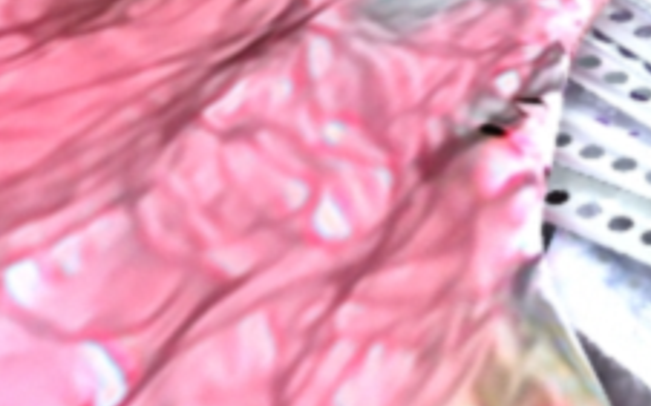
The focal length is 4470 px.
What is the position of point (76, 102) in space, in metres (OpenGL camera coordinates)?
(-0.087, 0.035, -1.569)

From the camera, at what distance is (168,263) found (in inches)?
60.28

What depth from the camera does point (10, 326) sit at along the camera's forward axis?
4.961ft

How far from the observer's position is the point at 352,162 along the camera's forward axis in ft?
5.10

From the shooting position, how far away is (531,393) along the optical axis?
4.908 ft

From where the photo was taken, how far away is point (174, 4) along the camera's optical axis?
1.61 metres

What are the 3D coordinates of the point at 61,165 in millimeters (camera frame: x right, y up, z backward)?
(-92, 13, -1553)

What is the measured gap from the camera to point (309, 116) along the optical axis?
1.57 metres

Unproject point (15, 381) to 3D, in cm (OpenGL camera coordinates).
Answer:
(-10.4, -6.0, -149.6)

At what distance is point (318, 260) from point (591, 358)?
99 millimetres

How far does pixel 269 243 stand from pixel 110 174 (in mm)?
63

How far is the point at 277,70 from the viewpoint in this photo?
159.2 cm

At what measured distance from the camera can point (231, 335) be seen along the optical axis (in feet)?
4.95

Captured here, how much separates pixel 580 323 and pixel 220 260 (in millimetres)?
125

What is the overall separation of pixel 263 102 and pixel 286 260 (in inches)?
3.00

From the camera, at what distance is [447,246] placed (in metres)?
1.53
